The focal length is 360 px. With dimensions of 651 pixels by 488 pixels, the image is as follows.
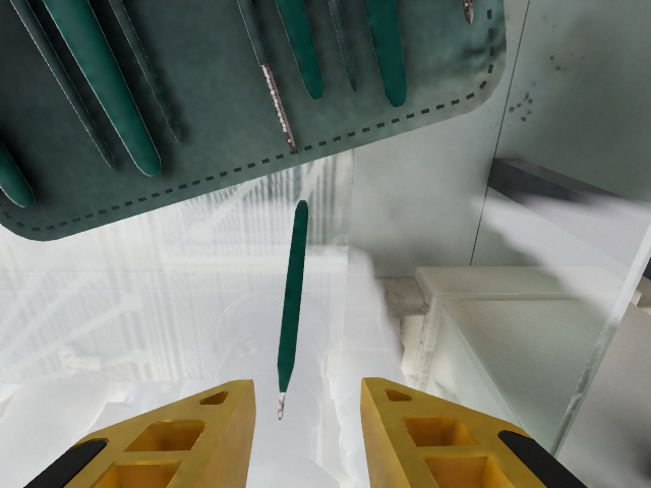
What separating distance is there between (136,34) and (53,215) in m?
0.050

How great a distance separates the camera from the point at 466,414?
7.1 centimetres

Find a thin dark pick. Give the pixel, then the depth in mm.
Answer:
(90, 126), 81 mm

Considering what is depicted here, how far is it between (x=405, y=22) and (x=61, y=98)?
0.258ft

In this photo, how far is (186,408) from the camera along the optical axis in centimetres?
7.5

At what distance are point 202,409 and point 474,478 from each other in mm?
53

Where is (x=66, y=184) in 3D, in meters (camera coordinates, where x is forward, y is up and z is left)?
(0.088, 0.015, 0.064)

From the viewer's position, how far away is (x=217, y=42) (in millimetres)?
77

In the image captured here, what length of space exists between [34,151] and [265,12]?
0.064 meters

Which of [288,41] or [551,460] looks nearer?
[551,460]

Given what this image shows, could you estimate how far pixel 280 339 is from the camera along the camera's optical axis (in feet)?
0.381

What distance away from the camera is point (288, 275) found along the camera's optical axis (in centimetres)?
10.6

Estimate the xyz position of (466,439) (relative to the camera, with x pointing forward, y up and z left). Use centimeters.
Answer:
(6.6, -3.6, -2.6)

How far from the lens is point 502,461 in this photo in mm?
57

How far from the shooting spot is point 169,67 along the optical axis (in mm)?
79

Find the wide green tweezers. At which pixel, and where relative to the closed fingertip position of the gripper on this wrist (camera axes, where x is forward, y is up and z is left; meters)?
(69, 12), offset (-0.024, 0.085, 0.045)

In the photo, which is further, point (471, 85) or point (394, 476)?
point (471, 85)

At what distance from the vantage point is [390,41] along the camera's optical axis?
78mm
